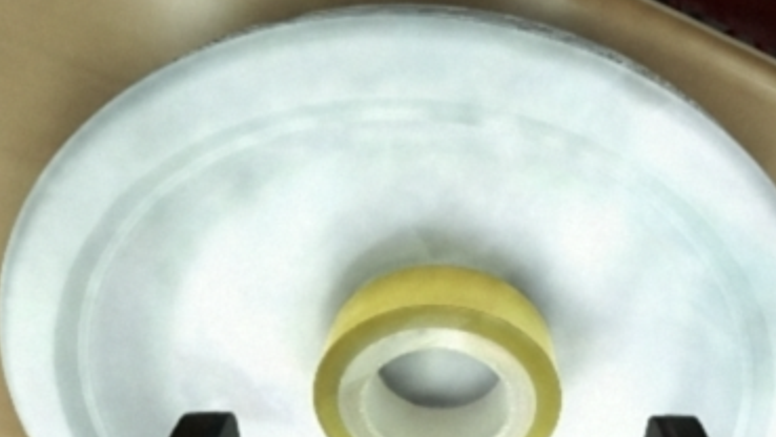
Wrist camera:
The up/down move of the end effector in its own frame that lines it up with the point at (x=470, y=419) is 1.6 centimeters down.
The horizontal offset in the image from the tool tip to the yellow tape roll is 0.2 centimeters to the left.
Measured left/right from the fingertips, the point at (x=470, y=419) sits 0.6 centimeters to the right.
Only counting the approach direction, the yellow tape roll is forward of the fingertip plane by 0.9 centimeters.
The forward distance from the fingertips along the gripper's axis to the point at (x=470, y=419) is 1.6 centimeters.
